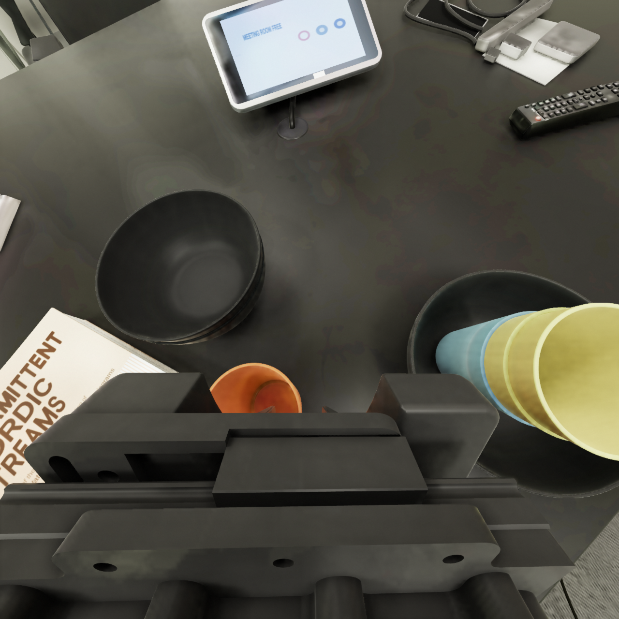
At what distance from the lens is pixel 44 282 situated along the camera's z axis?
1.065ft

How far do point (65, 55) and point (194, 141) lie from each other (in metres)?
0.511

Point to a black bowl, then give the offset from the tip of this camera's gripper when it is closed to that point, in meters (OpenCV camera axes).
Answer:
(164, 260), offset (-0.178, -0.132, 0.131)

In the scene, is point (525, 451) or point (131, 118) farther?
point (131, 118)

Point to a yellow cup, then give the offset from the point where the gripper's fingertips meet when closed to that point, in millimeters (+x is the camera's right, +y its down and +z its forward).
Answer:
[499,386], offset (127, -21, -12)

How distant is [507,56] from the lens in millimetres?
384

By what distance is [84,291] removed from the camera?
31.4cm

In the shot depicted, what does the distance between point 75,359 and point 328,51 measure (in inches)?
22.45

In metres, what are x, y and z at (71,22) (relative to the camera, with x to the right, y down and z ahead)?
(-0.798, -0.963, 0.740)

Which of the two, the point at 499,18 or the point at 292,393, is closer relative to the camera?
the point at 292,393

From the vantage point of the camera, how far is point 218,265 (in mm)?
285

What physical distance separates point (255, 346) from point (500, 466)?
24.9cm

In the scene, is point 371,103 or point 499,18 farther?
point 499,18

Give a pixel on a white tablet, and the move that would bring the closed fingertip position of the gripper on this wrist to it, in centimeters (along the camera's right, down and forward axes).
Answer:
(314,45), offset (1.5, -50.4, 21.2)

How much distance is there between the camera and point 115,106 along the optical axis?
1.462 ft

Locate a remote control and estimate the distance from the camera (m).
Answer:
[557,118], 0.310 m

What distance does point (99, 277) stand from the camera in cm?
22.3

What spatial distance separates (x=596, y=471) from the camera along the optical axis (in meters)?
0.159

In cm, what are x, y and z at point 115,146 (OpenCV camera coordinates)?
(-35.7, -30.0, 40.6)

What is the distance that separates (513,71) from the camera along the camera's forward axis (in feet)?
1.229

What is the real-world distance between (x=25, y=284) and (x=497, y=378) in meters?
0.576
